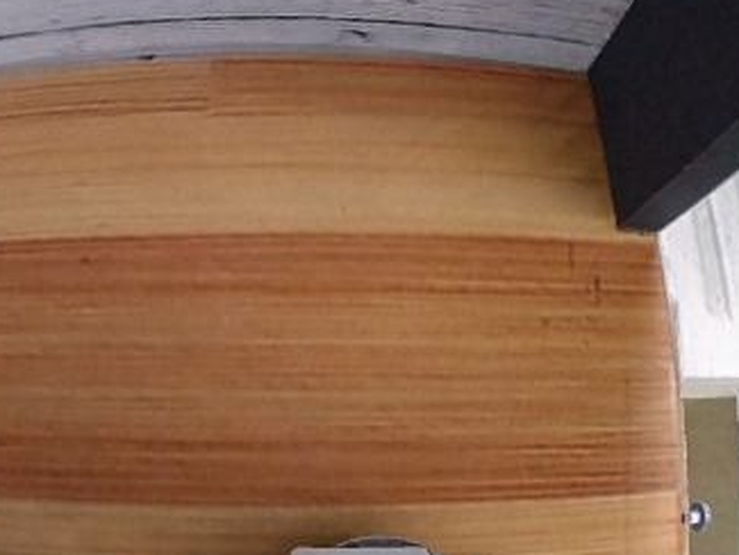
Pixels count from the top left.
(1) Depth of the surface at (x=105, y=144) from the viewer?
Solution: The camera is separated from the surface at (x=105, y=144) by 15.3 cm.
(2) Depth of the surface at (x=214, y=62) from the viewer?
Solution: By my estimate, the surface at (x=214, y=62) is 16.3 cm from the camera.
(3) Along the viewing direction, how far away is the surface at (x=658, y=271)?
Solution: In camera coordinates, the surface at (x=658, y=271) has a depth of 15.9 cm.
(4) Please determine whether the surface at (x=217, y=540) is closer to the camera than the surface at (x=465, y=324).
Solution: yep
